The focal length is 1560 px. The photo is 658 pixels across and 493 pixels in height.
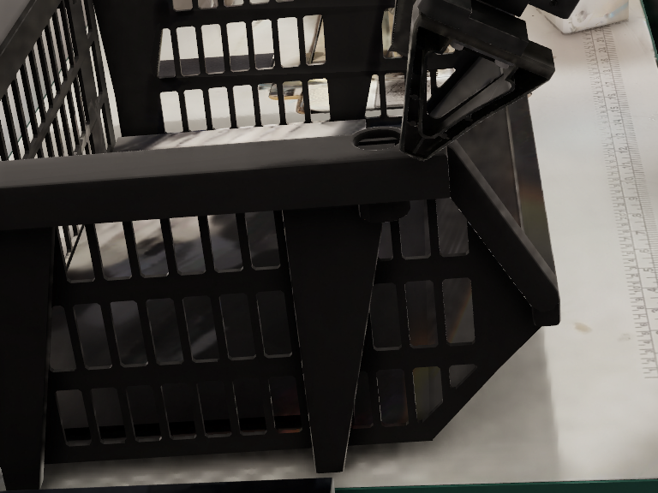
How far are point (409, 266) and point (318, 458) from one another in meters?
0.123

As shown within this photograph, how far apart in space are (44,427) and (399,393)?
0.197 metres

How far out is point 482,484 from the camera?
0.815 m

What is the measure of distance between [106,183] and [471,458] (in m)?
0.253

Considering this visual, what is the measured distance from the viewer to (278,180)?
28.79 inches

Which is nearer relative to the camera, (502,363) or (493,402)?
(502,363)

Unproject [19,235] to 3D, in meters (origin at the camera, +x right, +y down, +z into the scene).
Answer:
(-0.154, -0.005, 0.773)

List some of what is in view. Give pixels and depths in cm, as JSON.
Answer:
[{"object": "black crate", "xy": [409, 307], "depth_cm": 95.4}]

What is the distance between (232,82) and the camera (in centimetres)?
118.8

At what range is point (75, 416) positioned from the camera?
869mm

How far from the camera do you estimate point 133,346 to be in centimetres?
93.0

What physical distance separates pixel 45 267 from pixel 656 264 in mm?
415

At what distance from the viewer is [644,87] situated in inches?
49.19

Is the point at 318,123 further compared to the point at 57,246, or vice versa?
the point at 318,123

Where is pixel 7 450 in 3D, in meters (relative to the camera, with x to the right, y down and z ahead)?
(-0.173, 0.110, 0.836)

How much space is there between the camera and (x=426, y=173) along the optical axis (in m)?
0.727

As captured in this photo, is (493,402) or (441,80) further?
(441,80)

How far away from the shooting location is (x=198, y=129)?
126.2cm
